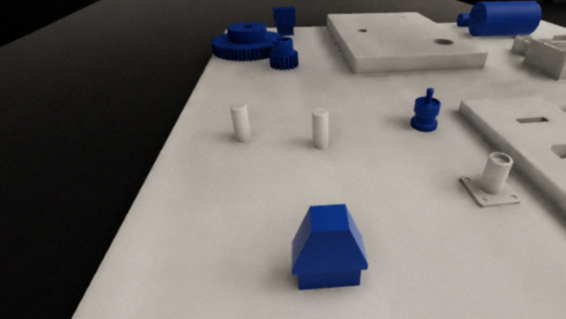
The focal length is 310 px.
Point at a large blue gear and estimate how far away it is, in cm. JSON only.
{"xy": [244, 39], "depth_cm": 26.0}
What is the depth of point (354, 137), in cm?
16.1
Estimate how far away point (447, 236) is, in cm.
10.8
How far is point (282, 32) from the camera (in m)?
0.320
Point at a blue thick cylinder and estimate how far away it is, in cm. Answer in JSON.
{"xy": [481, 22], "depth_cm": 31.0}
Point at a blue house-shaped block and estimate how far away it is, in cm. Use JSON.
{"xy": [321, 246], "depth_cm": 7.9}
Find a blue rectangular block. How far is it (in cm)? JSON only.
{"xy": [288, 20], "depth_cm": 31.3}
